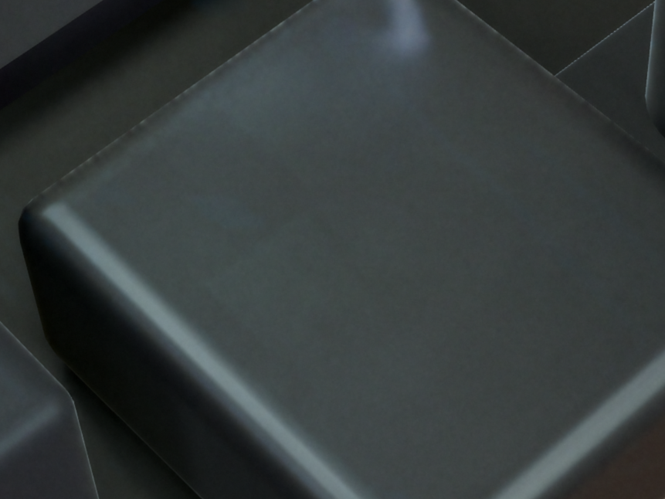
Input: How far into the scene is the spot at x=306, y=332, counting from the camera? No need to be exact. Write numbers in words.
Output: Forty-three centimetres.
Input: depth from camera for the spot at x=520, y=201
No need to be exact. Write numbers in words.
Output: Forty-four centimetres.
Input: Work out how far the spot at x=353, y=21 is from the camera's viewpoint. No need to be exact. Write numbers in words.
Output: Forty-seven centimetres.
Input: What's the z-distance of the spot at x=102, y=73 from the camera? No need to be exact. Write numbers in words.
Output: Fifty-three centimetres.
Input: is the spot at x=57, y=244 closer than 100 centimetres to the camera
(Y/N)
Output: Y.
